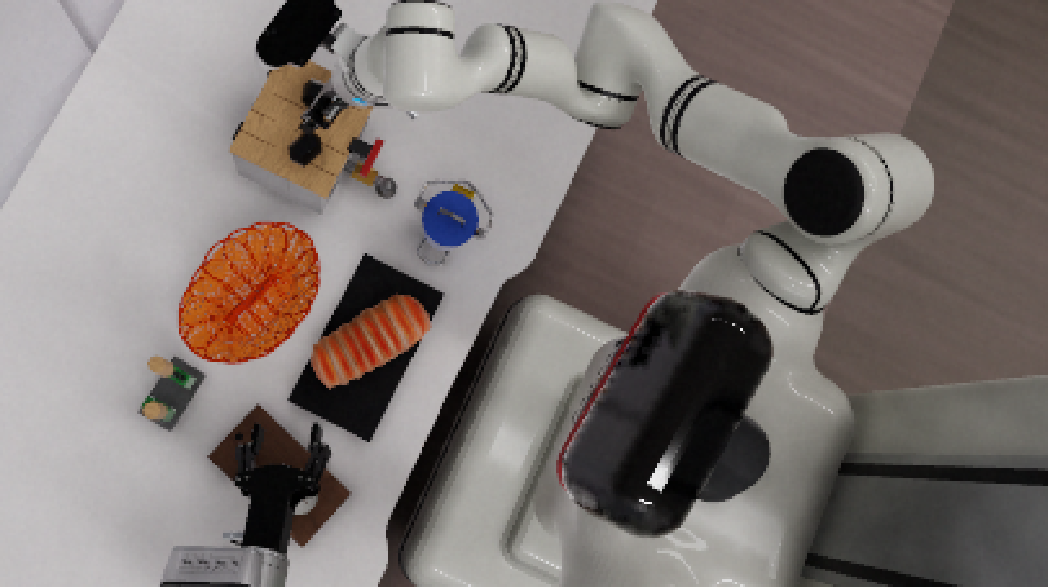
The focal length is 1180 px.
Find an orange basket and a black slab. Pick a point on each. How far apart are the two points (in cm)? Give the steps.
Orange basket: at (280, 324), depth ≈ 137.1 cm
Black slab: at (360, 399), depth ≈ 138.1 cm
Gap across the image ≈ 12.8 cm
Depth gap = 138.1 - 137.1 = 1.0 cm
Distance = √(gap across the image² + depth gap²) = √(12.8² + 1.0²) = 12.8 cm
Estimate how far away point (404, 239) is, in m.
1.431
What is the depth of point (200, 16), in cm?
146.2
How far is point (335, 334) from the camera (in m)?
1.363
